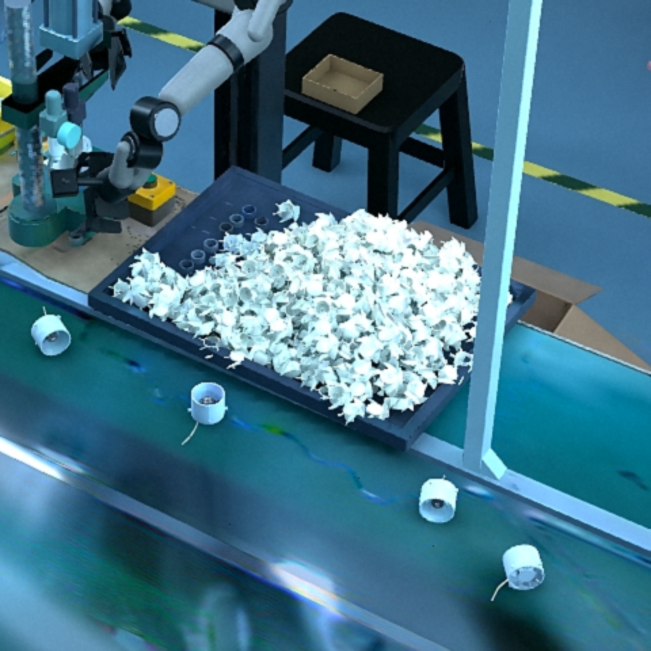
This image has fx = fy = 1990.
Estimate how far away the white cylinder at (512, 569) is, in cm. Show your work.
Actual size ~ 5.7 cm
Edges: (507, 550), (519, 589)
Size in pixels = sqrt((519 - 507)**2 + (589 - 550)**2) = 41 px
Depth = focal length * actual size / size in pixels = 1990 * 5.7 / 41 = 276.7 cm
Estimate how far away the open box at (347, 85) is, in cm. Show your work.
Actual size ~ 14.2 cm
Edges: (310, 71), (374, 96)
Size in pixels = sqrt((374 - 310)**2 + (96 - 71)**2) = 69 px
Depth = focal length * actual size / size in pixels = 1990 * 14.2 / 69 = 409.5 cm
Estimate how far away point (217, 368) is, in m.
3.09
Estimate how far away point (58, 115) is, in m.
3.08
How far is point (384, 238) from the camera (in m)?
3.14
